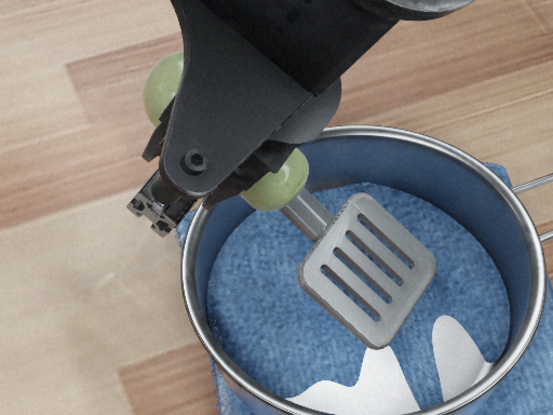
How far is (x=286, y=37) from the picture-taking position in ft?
0.787

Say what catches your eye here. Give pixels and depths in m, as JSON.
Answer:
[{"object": "silver pan", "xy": [413, 158], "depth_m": 0.356}]

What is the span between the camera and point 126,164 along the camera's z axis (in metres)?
0.387

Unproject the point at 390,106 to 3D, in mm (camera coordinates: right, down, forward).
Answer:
(39, -35, 404)

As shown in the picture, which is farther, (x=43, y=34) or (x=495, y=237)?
(x=43, y=34)

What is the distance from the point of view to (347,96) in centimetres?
40.6

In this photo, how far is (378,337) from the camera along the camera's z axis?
30.4 centimetres

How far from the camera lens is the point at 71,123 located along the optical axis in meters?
0.397

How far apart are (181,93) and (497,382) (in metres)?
0.122

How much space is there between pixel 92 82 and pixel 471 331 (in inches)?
6.23

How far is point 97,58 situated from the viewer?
1.359ft

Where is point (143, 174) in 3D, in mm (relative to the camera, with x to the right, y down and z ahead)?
(-44, -11, 385)

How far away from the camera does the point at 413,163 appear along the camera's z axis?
35.8cm

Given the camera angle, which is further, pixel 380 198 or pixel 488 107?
pixel 488 107

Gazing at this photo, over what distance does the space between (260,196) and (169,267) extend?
0.247ft

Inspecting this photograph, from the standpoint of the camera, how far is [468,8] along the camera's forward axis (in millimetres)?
432

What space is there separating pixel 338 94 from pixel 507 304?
0.367 feet

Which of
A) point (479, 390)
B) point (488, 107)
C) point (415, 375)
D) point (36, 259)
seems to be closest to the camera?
point (479, 390)
